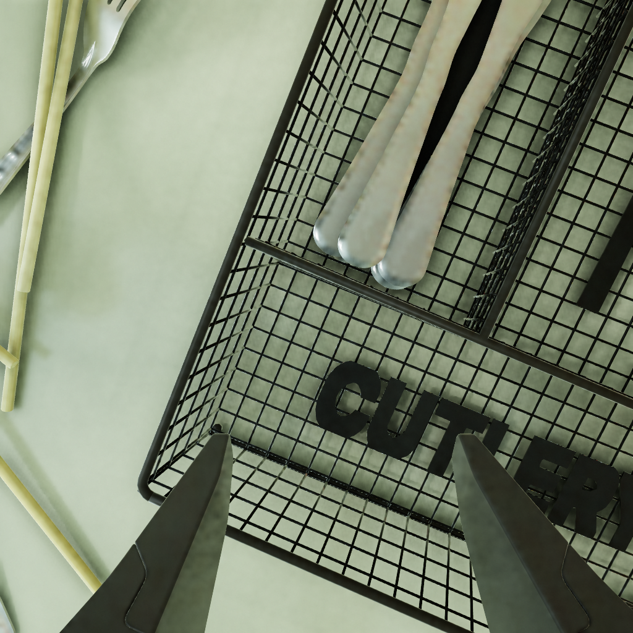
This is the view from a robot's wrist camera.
### Depth of the silver fork near column 101, row 15 from the viewer?
Options: 141 mm | 96 mm | 209 mm
209 mm

### what is distance of the point at column 387, row 15 to the camera
Options: 438 mm | 206 mm | 930 mm | 1975 mm
206 mm

### How far away does the bamboo chopstick near column 47, row 48 sit from the point where this was shot?
Options: 51 mm | 209 mm | 131 mm | 82 mm
209 mm

### The point at column 143, row 525 and the silver knife near column 378, row 214: which of them is farther from the lens?
Options: the point at column 143, row 525 | the silver knife near column 378, row 214
the point at column 143, row 525

### How far back from the lens is the point at column 117, row 61?
Options: 67 mm | 121 mm | 219 mm
219 mm

### Under 120 mm from the camera, the point at column 417, row 234?
Options: No | Yes
No

### Tell me how far into the scene the point at column 165, row 298 sits, measured from the camera.
Options: 50 mm | 227 mm | 107 mm
227 mm

